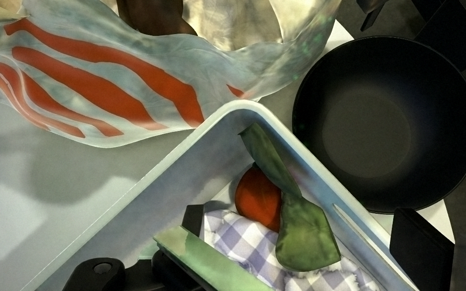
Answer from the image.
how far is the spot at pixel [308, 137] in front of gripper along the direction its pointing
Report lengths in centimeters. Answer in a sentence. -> Only counting the approach direction, the spot at pixel [308, 137] is forward of the fingertip plane by 23.9 cm.
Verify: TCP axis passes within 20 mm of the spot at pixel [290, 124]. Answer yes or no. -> No.
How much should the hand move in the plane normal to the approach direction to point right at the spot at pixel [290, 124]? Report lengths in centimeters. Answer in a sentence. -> To line the gripper up with the spot at pixel [290, 124] in its own frame, it should move 4.4 cm right and 1.4 cm down.
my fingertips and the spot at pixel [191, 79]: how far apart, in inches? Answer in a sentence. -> Distance from the claw tips to the spot at pixel [191, 79] is estimated at 6.4 in.
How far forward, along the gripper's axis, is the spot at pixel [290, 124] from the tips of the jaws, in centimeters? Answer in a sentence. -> Moving straight along its axis, the tool tip reaches the level of the spot at pixel [290, 124] after 26.0 cm.
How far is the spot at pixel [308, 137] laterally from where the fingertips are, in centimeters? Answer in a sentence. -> Lining my fingers up with the spot at pixel [308, 137] takes a sideways move of 6.0 cm right.
